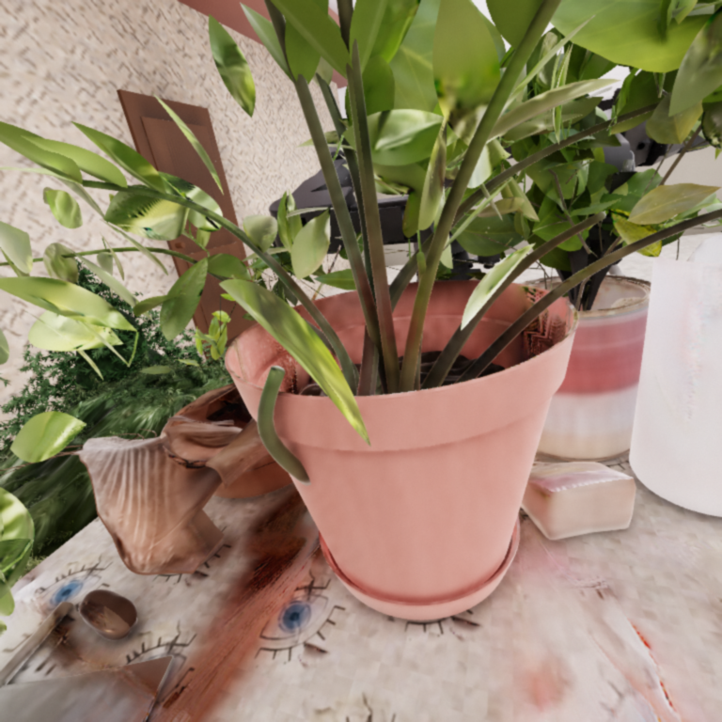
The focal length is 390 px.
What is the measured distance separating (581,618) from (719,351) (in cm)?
24.2

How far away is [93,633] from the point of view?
36.6 cm

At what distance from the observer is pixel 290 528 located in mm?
448

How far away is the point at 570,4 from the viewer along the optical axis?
9.72 inches

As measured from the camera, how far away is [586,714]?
25.7 centimetres

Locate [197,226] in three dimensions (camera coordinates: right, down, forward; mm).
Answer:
(-137, -113, 330)

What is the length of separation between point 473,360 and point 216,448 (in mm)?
315

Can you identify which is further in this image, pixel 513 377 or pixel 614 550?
pixel 614 550

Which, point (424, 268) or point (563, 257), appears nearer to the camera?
point (424, 268)

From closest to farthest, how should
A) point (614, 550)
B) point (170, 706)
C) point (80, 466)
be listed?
point (170, 706), point (614, 550), point (80, 466)

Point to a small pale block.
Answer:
(577,499)

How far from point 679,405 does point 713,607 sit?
0.161 metres

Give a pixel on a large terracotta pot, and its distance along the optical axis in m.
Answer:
[360,393], 0.270 m

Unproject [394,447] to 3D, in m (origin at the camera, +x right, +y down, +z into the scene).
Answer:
(0.018, 0.048, 0.217)

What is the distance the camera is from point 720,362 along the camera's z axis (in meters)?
0.322

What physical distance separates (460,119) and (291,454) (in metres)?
0.205

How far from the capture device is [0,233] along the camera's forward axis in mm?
184

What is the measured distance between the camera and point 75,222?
40.5 centimetres

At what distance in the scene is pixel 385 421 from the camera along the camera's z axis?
20.8cm
